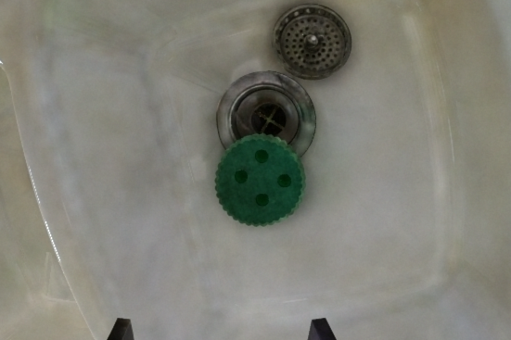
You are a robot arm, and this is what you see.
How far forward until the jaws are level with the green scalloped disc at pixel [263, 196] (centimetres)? 21.2cm
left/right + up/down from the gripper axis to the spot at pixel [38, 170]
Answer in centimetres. left 14.5cm / up 6.4cm
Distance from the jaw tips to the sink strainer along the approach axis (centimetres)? 16.8cm
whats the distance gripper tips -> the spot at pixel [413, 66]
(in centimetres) 32.0cm
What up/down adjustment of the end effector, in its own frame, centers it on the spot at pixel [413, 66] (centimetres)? up 16.7cm
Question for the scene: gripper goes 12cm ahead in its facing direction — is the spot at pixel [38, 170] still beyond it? no
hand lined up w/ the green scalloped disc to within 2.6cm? no
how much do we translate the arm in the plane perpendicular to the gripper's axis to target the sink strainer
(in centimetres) right 9.2cm / up 18.0cm
